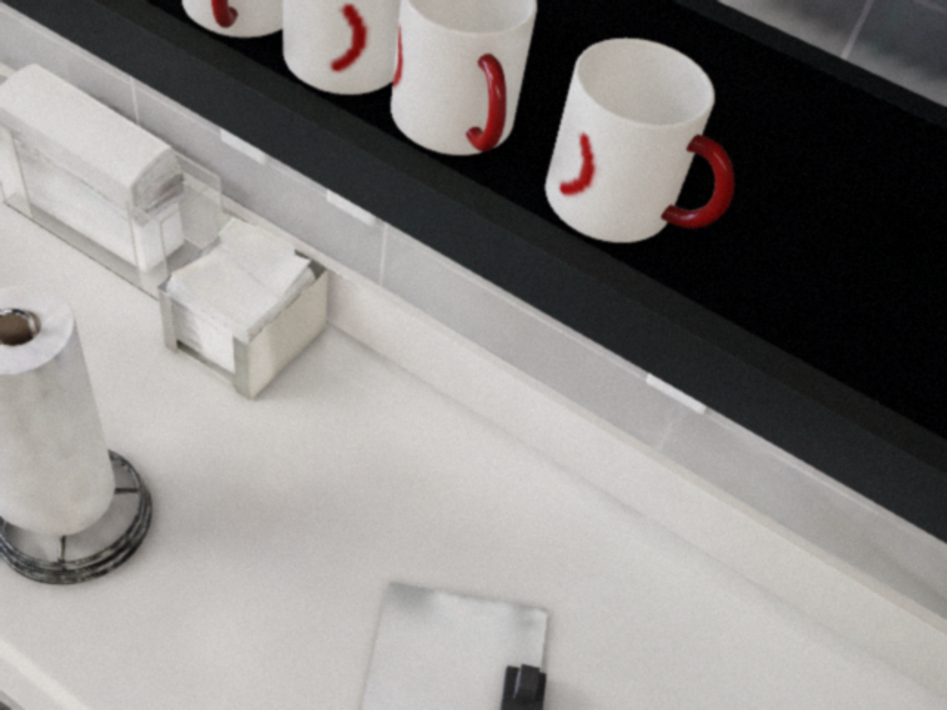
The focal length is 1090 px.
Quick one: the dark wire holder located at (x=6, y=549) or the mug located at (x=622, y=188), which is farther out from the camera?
dark wire holder
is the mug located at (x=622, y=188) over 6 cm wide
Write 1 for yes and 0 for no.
1
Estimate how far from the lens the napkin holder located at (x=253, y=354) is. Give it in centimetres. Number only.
129.6
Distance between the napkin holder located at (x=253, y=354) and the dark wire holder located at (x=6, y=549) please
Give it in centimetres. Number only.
34.4
